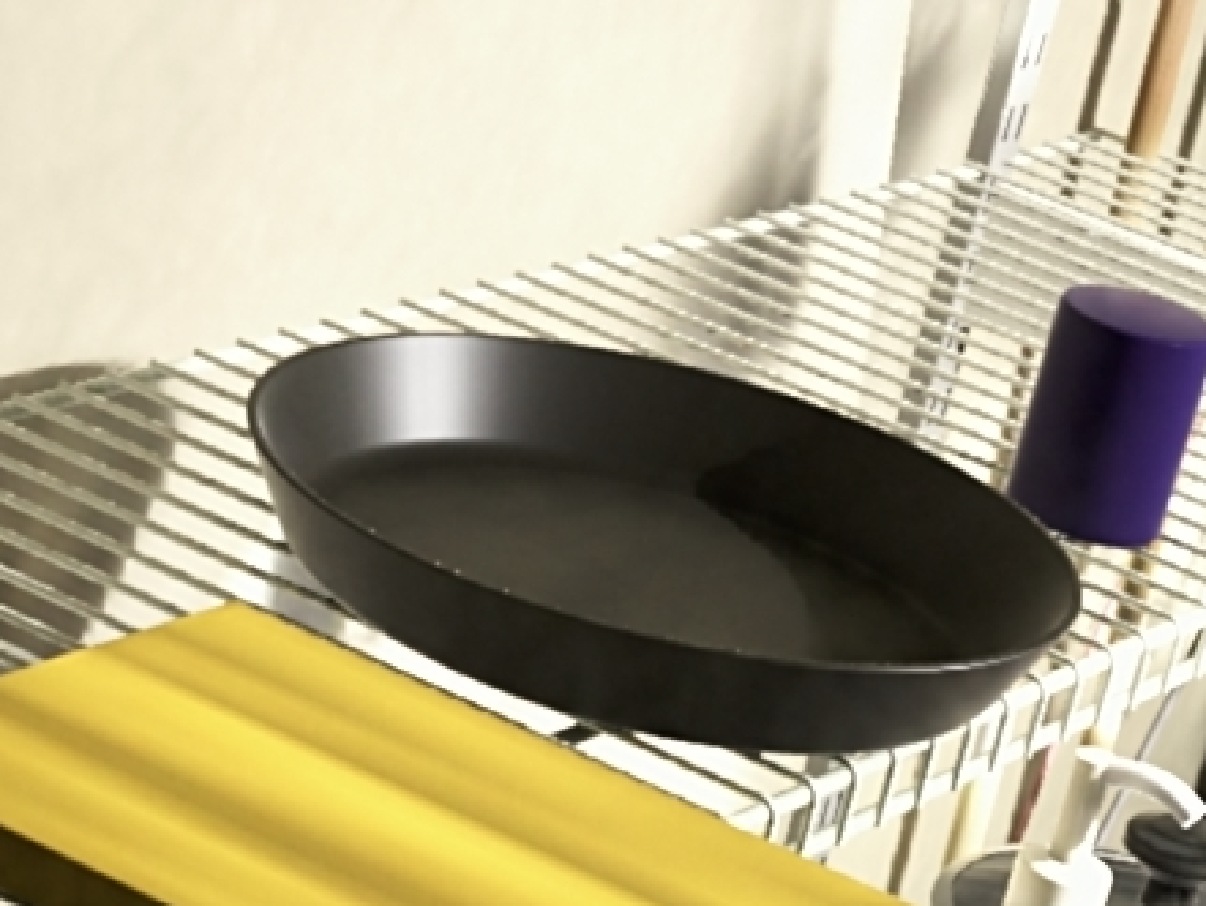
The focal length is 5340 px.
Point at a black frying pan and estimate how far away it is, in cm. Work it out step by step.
Location: (740, 555)
Edges: (253, 447), (1052, 647)
Size in the image = √((1052 − 253)² + (647 − 447)²) = 824 px
Physical size ≈ 25.1 cm
Depth = focal length × physical size ÷ size in the image = 5340 × 25.1 ÷ 824 = 162.7 cm
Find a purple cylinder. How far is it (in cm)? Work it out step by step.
Location: (1136, 394)
Edges: (1075, 539), (1145, 293)
Size in the image = √((1145 − 1075)² + (539 − 293)²) = 256 px
Physical size ≈ 8.9 cm
Depth = focal length × physical size ÷ size in the image = 5340 × 8.9 ÷ 256 = 185.6 cm
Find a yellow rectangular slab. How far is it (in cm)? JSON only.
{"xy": [206, 839], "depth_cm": 135.0}
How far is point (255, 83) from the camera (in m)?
1.749
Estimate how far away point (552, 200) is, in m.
1.956
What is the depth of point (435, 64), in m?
1.844
